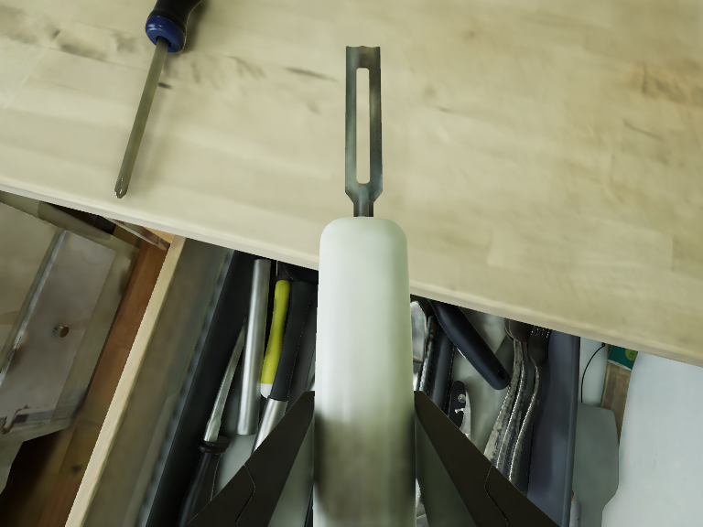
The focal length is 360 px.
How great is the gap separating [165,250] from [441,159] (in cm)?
109.3

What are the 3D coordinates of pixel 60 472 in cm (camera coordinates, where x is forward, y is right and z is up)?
(96.7, -77.9, -56.1)

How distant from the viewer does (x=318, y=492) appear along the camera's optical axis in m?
0.096

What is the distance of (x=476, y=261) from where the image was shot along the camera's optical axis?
204 millimetres

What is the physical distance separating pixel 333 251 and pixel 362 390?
39 millimetres

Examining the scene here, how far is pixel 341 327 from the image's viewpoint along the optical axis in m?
0.101

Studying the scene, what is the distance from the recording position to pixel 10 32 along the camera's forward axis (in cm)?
23.2

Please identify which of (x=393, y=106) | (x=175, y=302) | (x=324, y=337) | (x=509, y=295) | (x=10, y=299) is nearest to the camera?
(x=324, y=337)

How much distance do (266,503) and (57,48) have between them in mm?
297

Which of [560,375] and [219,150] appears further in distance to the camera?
[560,375]

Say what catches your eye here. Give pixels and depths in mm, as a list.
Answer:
- metal utensil (254, 313): 346 mm
- fork (519, 462): 341 mm
- white handled utensil (372, 285): 102 mm

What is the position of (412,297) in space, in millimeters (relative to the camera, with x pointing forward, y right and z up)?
(381, 64, -36)

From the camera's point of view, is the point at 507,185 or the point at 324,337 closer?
the point at 324,337

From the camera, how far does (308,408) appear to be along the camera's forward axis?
101 mm

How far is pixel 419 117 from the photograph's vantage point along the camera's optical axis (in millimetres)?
225

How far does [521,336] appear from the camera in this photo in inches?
14.19

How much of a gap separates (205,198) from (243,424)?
224 millimetres

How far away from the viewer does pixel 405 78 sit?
0.759 feet
